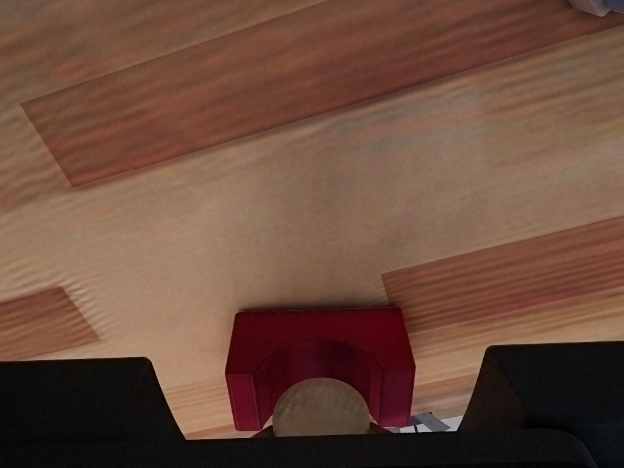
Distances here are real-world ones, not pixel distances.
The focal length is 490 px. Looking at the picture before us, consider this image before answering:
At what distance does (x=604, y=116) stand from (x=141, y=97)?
131 millimetres

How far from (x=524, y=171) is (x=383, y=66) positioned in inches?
2.17

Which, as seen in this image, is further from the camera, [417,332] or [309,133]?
[417,332]

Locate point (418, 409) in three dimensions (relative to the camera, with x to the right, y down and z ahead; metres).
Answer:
(0.045, 0.075, 0.210)

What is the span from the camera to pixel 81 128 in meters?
0.142

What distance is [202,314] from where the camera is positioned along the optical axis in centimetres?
18.0

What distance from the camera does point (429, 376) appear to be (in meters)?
0.199

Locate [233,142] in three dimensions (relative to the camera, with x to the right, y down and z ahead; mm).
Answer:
(-23, -27, 144)

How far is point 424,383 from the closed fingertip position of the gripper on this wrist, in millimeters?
64

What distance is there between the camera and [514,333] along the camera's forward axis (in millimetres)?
187

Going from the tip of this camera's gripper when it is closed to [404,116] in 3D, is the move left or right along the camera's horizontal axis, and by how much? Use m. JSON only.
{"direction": "right", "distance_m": 0.025}

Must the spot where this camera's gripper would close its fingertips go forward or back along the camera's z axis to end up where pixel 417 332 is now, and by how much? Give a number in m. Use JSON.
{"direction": "forward", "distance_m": 0.032}

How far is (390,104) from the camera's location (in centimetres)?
13.9

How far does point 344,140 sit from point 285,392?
0.077m

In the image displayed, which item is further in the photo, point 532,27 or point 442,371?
point 442,371

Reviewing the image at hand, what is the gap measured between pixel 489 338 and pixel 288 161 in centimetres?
10.5

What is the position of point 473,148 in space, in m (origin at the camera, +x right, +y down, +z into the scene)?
(0.048, -0.025, 0.146)

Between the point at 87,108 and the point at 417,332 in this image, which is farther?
the point at 417,332

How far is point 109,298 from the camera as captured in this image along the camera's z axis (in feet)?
0.576

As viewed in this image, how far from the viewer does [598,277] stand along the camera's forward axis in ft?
0.566

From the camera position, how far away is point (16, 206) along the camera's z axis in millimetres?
155

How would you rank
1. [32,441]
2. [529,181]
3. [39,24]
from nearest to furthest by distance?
[32,441]
[39,24]
[529,181]

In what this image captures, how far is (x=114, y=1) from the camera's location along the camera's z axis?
124mm

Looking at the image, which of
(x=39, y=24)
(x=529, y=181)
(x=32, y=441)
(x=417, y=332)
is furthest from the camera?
(x=417, y=332)

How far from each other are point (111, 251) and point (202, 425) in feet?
0.307

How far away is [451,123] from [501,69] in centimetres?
1.9

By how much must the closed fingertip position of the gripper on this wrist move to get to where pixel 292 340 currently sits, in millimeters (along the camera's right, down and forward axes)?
(-9, -27, 10)
